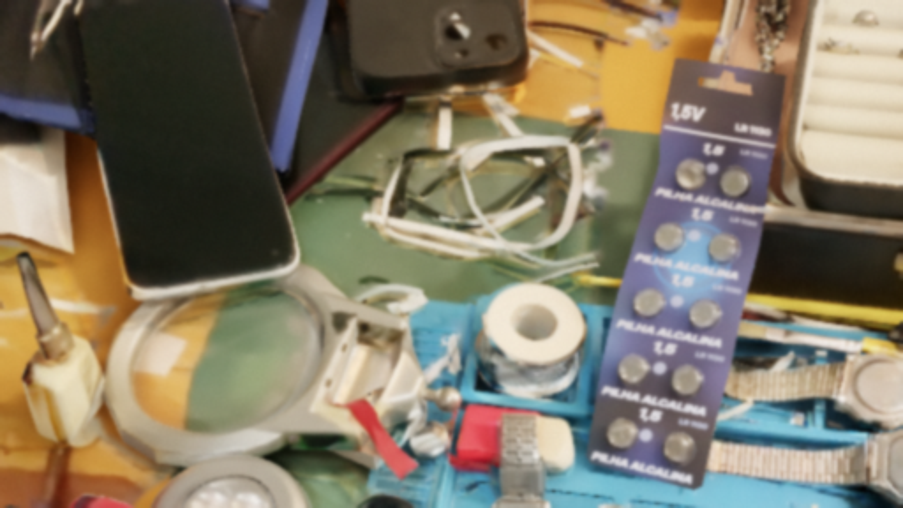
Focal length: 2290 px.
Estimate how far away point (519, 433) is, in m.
0.92
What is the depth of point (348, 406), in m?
0.92
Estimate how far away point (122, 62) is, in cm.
101.9
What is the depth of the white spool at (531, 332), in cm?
95.2
